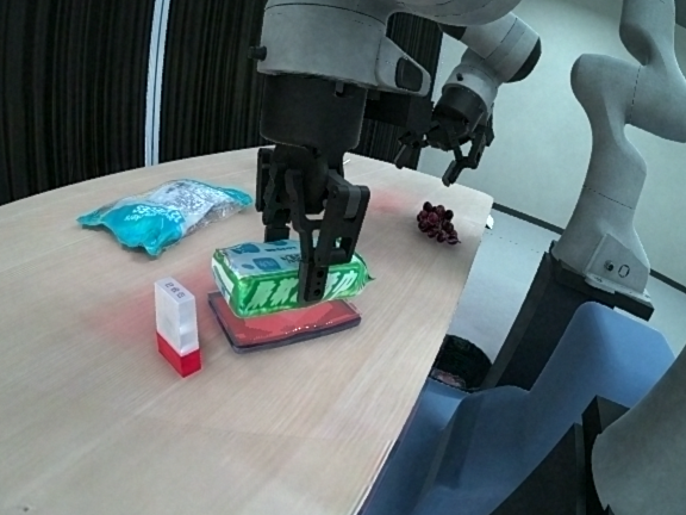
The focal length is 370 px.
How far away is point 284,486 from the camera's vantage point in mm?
181

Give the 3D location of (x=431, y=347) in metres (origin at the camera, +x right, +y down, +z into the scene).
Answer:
(0.084, 0.083, 0.332)

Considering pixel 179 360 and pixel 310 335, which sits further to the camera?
pixel 310 335

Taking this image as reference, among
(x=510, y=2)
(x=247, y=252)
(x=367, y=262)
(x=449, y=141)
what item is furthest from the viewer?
(x=449, y=141)

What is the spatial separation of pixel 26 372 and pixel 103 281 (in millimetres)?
141

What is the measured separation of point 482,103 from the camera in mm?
544

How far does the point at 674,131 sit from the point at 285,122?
0.62 meters

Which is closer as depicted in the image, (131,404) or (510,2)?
(510,2)

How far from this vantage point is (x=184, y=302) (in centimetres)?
21.7

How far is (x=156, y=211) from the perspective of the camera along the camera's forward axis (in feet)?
1.36

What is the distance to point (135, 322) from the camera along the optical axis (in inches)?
11.02

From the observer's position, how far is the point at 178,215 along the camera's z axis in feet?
1.39

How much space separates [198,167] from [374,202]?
0.40 meters

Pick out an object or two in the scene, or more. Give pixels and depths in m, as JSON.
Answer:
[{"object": "green wipes pack", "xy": [257, 279], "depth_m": 0.263}, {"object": "white stamp", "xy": [170, 345], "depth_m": 0.238}, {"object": "blue snack bag", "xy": [181, 206], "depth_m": 0.464}]

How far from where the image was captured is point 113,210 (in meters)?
0.42

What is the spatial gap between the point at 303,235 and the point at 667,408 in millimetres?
282

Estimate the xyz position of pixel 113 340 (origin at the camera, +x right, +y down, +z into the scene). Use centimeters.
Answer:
(-18.6, 6.6, 25.4)

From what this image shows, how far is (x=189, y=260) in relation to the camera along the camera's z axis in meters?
0.39
